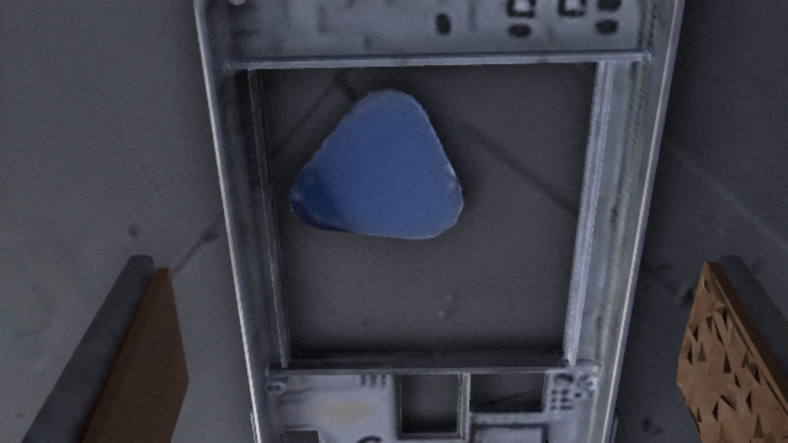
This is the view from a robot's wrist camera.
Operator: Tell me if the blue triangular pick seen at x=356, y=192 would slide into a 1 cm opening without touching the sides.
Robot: nope
